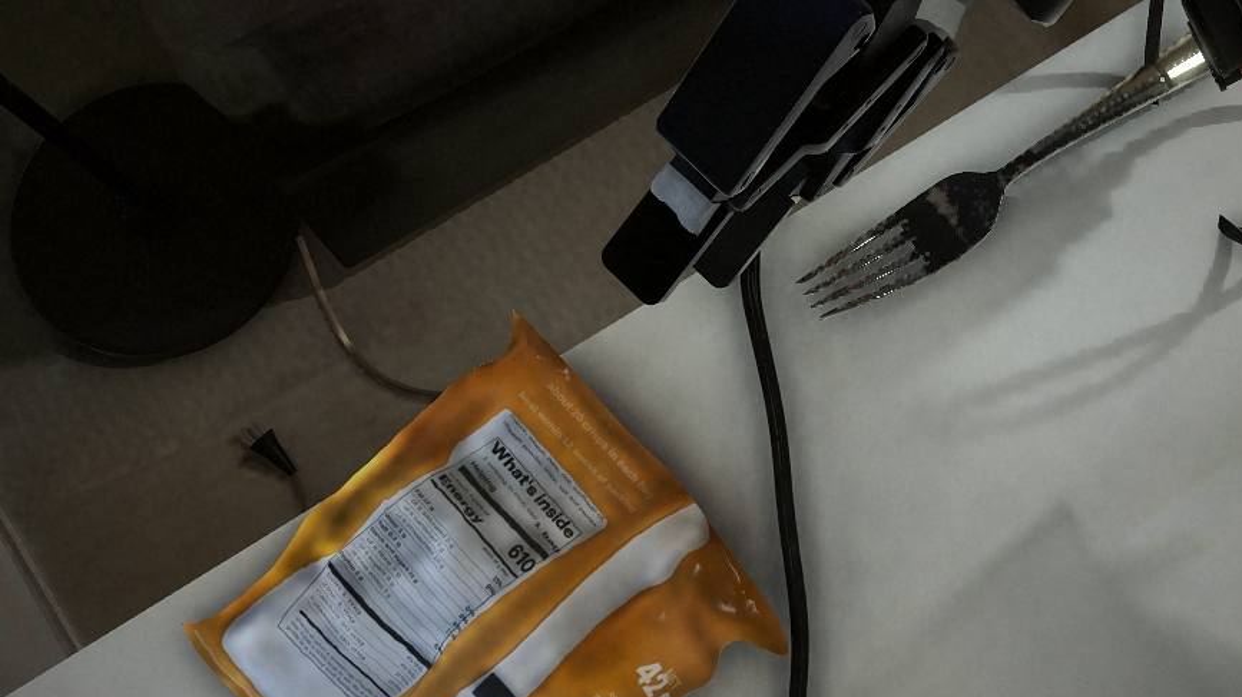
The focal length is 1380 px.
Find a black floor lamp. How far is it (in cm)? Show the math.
Pixel: (205, 245)
Opposite edges: (10, 213), (299, 228)
Span in the image = √((299 - 10)² + (228 - 213)²) = 289 px
True span ≈ 25.1 cm
Depth = focal length · true span / span in the image = 1380 · 25.1 / 289 = 119.9 cm
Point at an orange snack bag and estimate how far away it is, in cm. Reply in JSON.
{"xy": [484, 618], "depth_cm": 41.9}
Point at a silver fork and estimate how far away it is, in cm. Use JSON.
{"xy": [960, 212], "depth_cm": 47.9}
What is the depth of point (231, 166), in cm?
122.9
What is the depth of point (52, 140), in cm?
103.8
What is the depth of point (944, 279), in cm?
47.8
